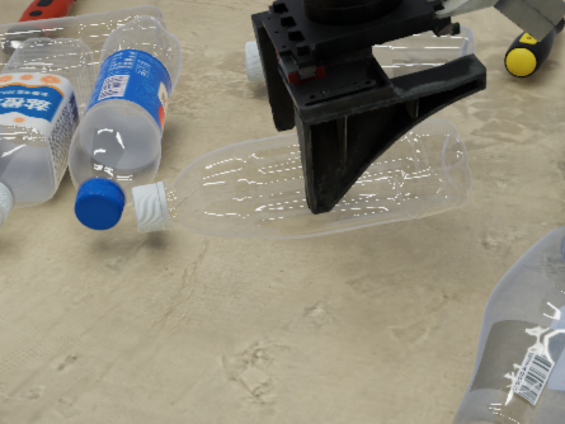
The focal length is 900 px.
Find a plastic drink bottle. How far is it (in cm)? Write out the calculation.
Location: (154, 56)
Edge pixels: (90, 98), (164, 120)
Size in pixels = √((164 - 90)² + (120 - 98)²) = 77 px
Actual size ≈ 5.5 cm
Depth = focal length × actual size / size in pixels = 900 × 5.5 / 77 = 64.3 cm
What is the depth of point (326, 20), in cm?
49.6
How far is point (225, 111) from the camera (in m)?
0.72
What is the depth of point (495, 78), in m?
0.74
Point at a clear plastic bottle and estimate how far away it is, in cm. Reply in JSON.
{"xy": [26, 144], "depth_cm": 58.9}
